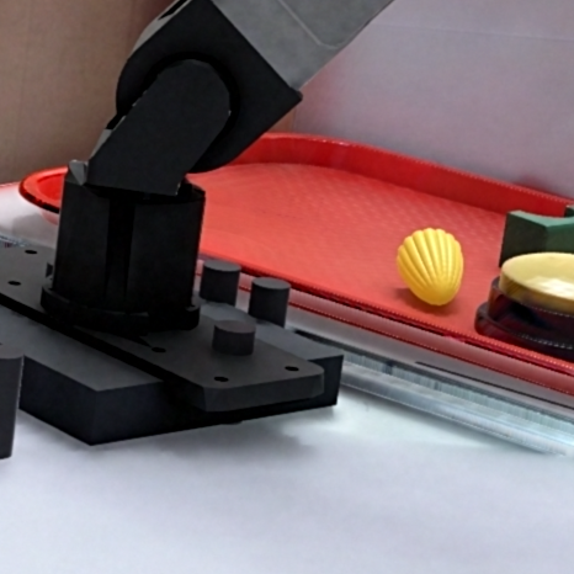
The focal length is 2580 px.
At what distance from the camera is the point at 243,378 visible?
3.488 feet

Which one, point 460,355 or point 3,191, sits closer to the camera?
point 460,355

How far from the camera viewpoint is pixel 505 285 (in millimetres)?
1208

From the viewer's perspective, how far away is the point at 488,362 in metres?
1.176

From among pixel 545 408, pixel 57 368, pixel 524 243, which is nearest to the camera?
pixel 57 368

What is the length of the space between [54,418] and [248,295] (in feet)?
0.713

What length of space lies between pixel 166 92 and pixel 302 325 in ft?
0.626

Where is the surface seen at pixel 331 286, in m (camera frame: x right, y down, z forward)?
(0.022, 0.000, 1.269)

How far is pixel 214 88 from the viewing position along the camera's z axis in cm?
106.5

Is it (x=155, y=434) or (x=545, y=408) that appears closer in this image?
(x=155, y=434)

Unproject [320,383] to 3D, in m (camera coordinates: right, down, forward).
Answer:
(0.014, 0.041, 1.088)

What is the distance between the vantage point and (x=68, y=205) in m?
1.108

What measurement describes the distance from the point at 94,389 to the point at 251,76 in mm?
146

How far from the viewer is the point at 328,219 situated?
140.0 cm

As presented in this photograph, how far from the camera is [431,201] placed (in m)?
1.478

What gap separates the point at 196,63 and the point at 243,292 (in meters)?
0.220

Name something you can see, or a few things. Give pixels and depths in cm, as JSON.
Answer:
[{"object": "yellow toy", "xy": [439, 265], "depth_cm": 125.0}]

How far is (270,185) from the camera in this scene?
4.793 feet
